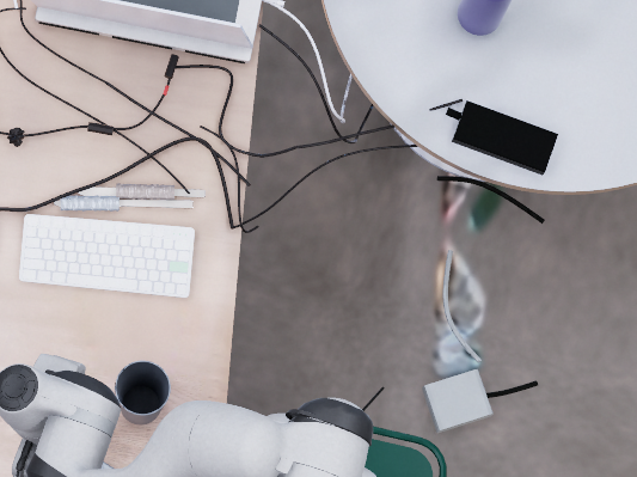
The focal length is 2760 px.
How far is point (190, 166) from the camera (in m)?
4.52
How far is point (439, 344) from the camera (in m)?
5.24
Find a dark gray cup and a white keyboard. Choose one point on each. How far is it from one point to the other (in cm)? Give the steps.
Dark gray cup: pixel (133, 395), depth ≈ 442.4 cm
White keyboard: pixel (161, 268), depth ≈ 447.0 cm
Difference in the image plane ≈ 20.7 cm
Depth difference = 447.0 - 442.4 = 4.6 cm
Distance = √(difference in the image plane² + depth difference²) = √(20.7² + 4.6²) = 21.2 cm
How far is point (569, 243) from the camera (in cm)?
529.4
